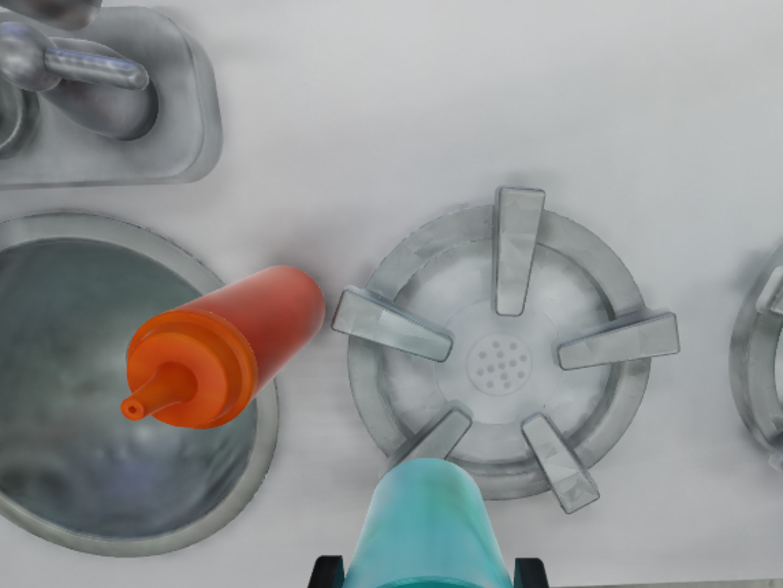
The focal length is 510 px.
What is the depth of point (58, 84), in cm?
15.0
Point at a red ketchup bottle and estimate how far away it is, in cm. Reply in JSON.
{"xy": [263, 332], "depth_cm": 15.3}
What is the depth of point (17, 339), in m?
0.257
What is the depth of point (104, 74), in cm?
14.2
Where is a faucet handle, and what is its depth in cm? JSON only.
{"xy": [85, 78], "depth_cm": 14.3}
